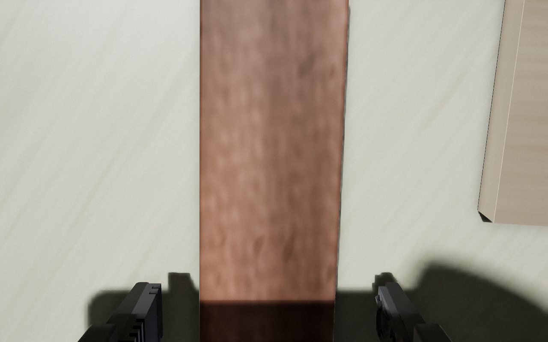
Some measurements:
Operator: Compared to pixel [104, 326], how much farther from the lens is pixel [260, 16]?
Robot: Around 0.026 m.
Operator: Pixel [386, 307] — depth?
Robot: Around 0.169 m.
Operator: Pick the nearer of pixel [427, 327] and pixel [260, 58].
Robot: Pixel [427, 327].
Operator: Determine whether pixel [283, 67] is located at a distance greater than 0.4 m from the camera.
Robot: No.
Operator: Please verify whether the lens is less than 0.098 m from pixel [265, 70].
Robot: No.
